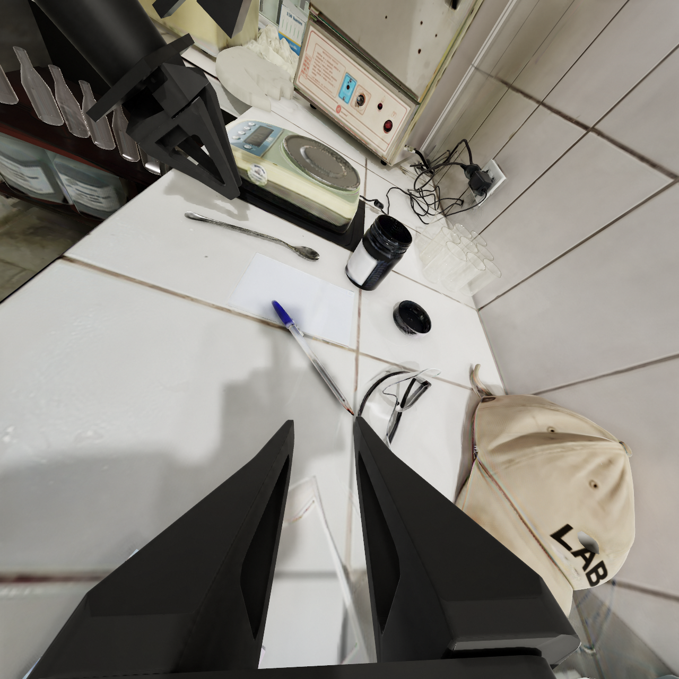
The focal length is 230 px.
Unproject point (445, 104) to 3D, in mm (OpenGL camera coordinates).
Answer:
(372, 821, -791)

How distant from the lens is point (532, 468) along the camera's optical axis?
0.730 ft

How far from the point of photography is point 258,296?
0.882ft

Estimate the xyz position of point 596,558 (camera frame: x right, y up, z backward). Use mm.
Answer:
(218, -185, -191)

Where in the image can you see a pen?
(303, 342)

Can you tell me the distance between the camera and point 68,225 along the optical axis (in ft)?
3.516

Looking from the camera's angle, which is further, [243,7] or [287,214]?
[287,214]

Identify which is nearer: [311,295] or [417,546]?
[417,546]

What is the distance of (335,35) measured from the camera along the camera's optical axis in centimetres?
55.5

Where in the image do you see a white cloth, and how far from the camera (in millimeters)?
(253, 75), 570 millimeters

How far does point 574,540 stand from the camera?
0.194m

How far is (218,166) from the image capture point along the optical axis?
0.737 ft

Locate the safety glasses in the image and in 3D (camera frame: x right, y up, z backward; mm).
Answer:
(374,406), at (38, -71, -241)

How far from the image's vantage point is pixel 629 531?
0.622 feet

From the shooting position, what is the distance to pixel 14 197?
0.905 meters

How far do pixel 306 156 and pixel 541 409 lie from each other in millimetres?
476

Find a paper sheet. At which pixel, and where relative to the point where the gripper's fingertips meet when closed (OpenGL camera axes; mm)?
[293, 292], offset (-53, 105, -185)

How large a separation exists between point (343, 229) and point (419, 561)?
42.0 centimetres

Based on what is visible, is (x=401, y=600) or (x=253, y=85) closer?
(x=401, y=600)

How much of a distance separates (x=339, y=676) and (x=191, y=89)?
318mm

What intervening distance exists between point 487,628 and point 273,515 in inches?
2.89
